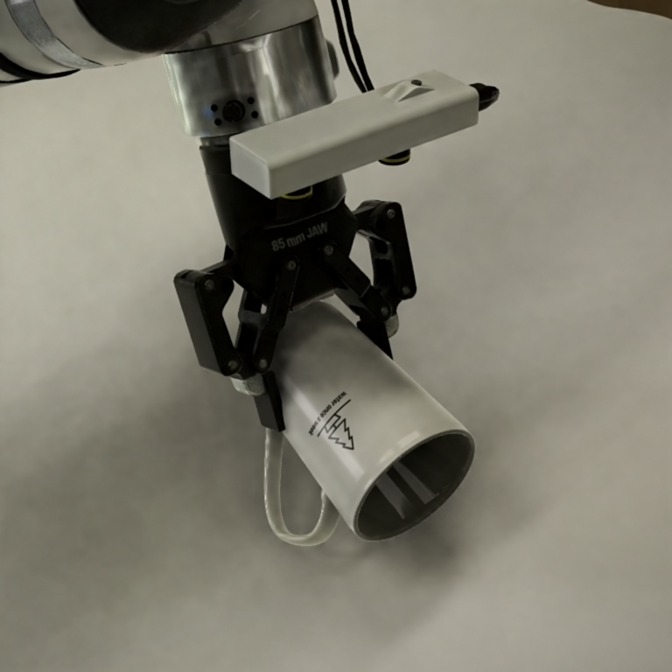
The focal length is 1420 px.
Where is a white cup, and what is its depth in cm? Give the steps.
Location: (354, 451)
Edge pixels: (266, 515), (402, 369)
Size in the image = sqrt((402 - 266)**2 + (515 - 369)**2) = 200 px
Real size ~ 11.7 cm
Distance = focal length * real size / size in the image = 1420 * 11.7 / 200 = 83.1 cm
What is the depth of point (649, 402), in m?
0.881
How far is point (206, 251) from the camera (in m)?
0.986
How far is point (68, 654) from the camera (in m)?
0.817
